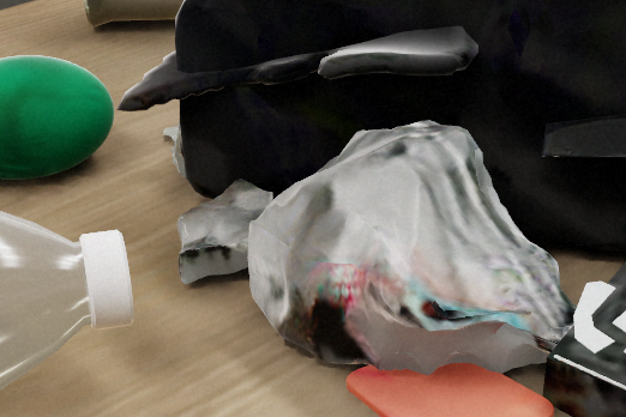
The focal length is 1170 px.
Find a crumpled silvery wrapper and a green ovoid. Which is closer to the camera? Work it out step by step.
Crumpled silvery wrapper: at (371, 276), depth ≈ 31.9 cm
Green ovoid: at (53, 110), depth ≈ 46.0 cm
Depths: 31.9 < 46.0
Answer: crumpled silvery wrapper
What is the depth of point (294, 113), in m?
0.406
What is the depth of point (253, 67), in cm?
39.9
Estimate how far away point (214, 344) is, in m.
0.363
